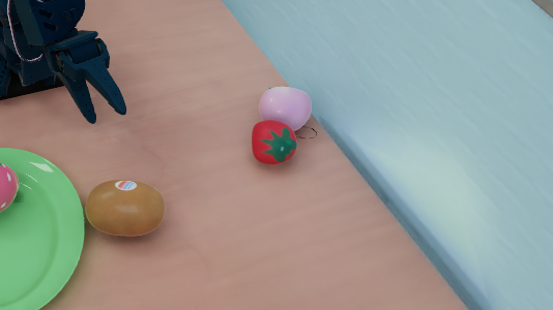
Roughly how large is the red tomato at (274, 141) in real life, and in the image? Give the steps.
True span ≈ 5.1 cm
Edges: (274, 120), (274, 165)
Span in the image = 165 - 120 = 45 px
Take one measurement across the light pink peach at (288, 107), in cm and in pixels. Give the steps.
True span ≈ 6.1 cm
Edges: (261, 98), (309, 114)
Span in the image = sqrt((309 - 261)^2 + (114 - 98)^2) = 51 px
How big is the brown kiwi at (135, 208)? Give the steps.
True span ≈ 7.8 cm
Edges: (85, 208), (165, 208)
Span in the image = 165 - 85 = 80 px
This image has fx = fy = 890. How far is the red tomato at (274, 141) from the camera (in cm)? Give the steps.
Distance = focal length * true span / span in the image = 890 * 5.1 / 45 = 100.9 cm
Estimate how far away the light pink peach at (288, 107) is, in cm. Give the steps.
Distance = focal length * true span / span in the image = 890 * 6.1 / 51 = 106.5 cm
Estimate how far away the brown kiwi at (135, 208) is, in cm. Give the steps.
Distance = focal length * true span / span in the image = 890 * 7.8 / 80 = 86.8 cm
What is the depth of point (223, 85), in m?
1.116
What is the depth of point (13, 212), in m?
0.896
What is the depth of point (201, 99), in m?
1.087
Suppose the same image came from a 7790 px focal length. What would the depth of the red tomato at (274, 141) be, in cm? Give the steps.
Distance = focal length * true span / span in the image = 7790 * 5.1 / 45 = 882.9 cm
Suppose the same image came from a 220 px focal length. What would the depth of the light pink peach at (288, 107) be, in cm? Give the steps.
Distance = focal length * true span / span in the image = 220 * 6.1 / 51 = 26.3 cm
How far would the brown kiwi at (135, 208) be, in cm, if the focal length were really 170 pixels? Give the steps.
Distance = focal length * true span / span in the image = 170 * 7.8 / 80 = 16.6 cm
